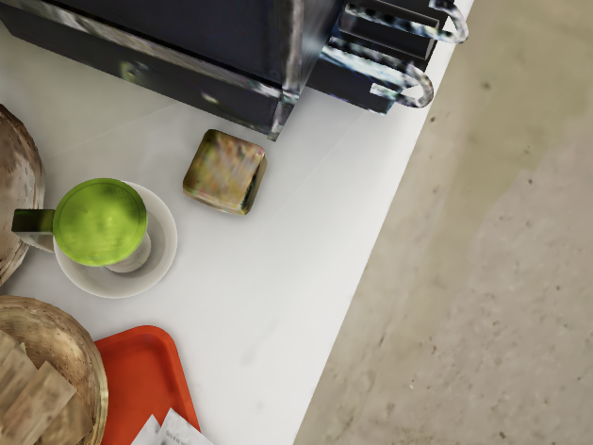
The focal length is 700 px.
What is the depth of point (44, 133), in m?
0.781
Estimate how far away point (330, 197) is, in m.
0.791
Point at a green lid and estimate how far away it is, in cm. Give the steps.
Position in the image: (88, 215)
Edge pixels: (52, 222), (148, 222)
Span in pixels = 148 - 52 = 96 px
Physical span: about 8.5 cm
Depth = focal length * physical span / span in pixels = 700 * 8.5 / 96 = 62.0 cm
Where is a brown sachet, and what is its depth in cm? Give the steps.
Position in the image: (42, 413)
Edge pixels: (17, 397), (49, 423)
Span in pixels = sqrt((49 - 17)^2 + (423 - 397)^2) = 41 px
Physical span: about 3.8 cm
Depth = focal length * physical span / span in pixels = 700 * 3.8 / 41 = 64.9 cm
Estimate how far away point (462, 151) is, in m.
1.815
